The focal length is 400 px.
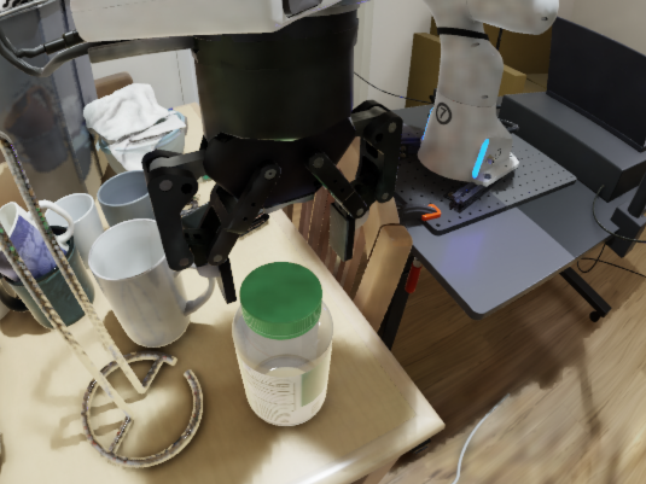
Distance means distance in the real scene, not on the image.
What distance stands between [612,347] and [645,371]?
0.630 ft

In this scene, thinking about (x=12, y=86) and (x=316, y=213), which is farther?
(x=316, y=213)

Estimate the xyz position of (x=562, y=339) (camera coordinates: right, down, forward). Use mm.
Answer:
(943, 373, 1356)

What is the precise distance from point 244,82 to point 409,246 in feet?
1.022

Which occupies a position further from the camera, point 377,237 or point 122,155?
point 122,155

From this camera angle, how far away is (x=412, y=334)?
54.03 inches

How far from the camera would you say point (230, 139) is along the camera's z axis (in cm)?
17.5

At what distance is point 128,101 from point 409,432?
672mm

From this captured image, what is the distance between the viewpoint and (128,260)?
0.413 m

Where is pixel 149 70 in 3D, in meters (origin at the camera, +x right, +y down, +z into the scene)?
(-0.716, -0.726, 1.469)

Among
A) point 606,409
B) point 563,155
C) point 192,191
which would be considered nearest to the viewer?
point 192,191

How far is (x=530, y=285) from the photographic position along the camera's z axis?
22.07 inches

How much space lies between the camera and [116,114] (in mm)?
599

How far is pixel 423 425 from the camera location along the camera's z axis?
1.197 ft

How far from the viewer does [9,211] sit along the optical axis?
367 mm

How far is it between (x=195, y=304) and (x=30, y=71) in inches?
11.55

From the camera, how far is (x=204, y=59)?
145 mm
